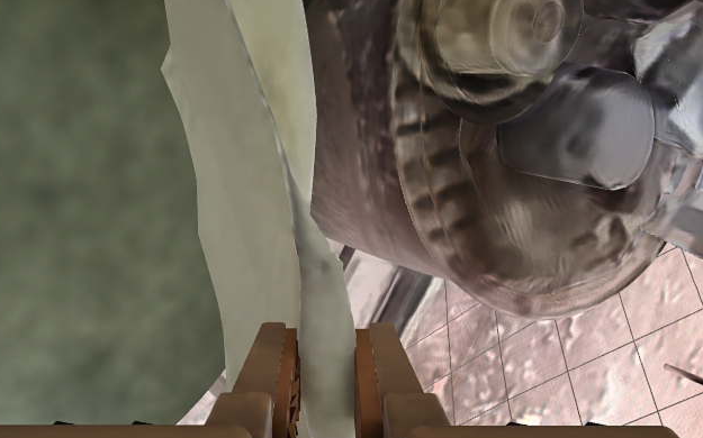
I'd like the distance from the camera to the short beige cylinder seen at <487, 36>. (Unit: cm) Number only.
46.2

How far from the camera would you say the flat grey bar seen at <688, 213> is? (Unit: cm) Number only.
64.5

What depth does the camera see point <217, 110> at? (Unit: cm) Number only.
18.8

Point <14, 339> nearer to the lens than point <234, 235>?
no

